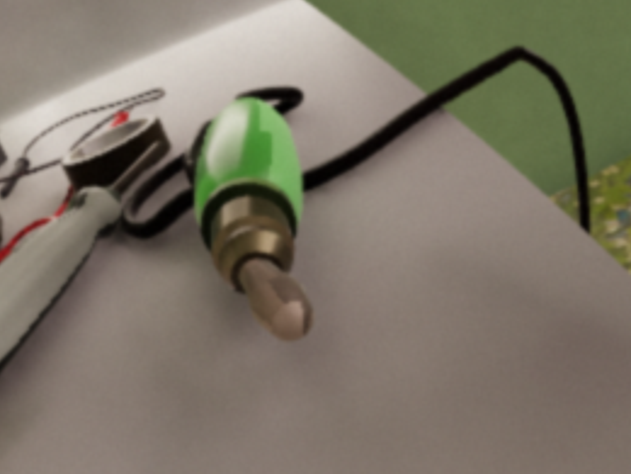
Please compare the spot at pixel 88,273 and the green soldering iron @ 239,181 and say which is nearer to the camera.
green soldering iron @ 239,181

Would you say the spot at pixel 6,105 sits under 0.4 m away from the camera? Return a boolean.
False

Distance from camera: which is greater, the spot at pixel 290,166 or the spot at pixel 506,412?
spot at pixel 290,166

Need the closer of the spot at pixel 6,13 and the spot at pixel 627,443 to the camera.
spot at pixel 627,443

In this photo, does the spot at pixel 197,10 lie less than 0.5 m from the point the shot was taken from? Return a boolean.
False

What's the as-the-crow-flies distance from the spot at pixel 88,273 to the green soldering iron @ 239,181, in m? Leave out the unit.
0.090

